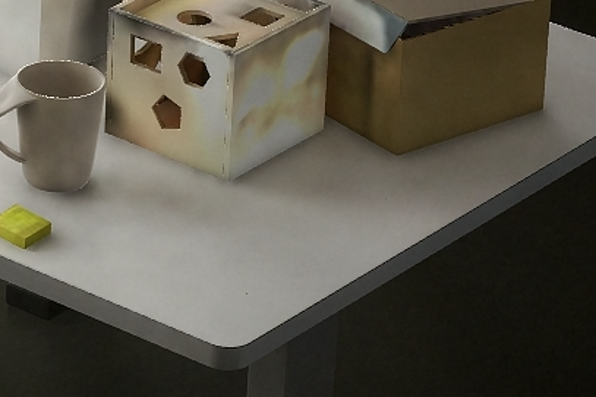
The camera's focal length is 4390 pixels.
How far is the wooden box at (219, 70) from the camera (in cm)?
416.9
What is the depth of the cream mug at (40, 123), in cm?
401.3
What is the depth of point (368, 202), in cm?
401.8
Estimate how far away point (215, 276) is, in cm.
387.8
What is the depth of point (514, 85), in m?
4.171
